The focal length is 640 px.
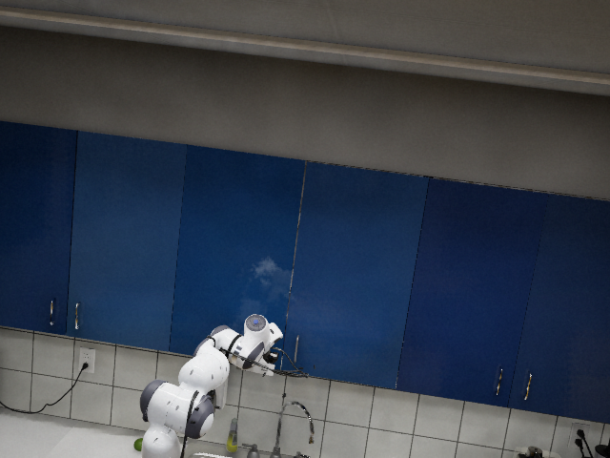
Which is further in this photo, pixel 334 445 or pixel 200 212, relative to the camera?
pixel 334 445

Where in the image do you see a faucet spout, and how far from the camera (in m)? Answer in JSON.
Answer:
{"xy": [278, 434], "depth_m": 2.890}

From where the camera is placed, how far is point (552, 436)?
2862mm

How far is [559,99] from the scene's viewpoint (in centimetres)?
228.8

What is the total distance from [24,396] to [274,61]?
6.621ft

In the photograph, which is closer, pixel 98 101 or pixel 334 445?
pixel 98 101

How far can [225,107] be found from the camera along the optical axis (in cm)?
239.9

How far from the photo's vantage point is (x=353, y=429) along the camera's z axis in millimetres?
2944

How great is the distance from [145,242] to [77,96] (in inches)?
24.21

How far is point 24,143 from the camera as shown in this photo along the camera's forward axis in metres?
2.48

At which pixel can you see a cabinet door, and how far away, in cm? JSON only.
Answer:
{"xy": [361, 331], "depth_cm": 247.7}

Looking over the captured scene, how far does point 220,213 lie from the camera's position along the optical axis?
244.9 centimetres

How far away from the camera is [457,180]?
239.6 cm

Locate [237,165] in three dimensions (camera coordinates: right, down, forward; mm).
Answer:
(-254, -239, 2412)

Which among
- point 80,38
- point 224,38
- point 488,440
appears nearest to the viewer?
point 224,38

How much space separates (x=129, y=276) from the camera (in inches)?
99.42

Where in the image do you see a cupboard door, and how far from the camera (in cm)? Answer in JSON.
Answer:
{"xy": [7, 273], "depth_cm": 257.3}

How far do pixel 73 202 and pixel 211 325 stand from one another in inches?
28.45

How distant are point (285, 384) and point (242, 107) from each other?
50.96 inches

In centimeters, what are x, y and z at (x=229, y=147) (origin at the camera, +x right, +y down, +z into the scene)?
(-28.7, -30.9, 242.4)
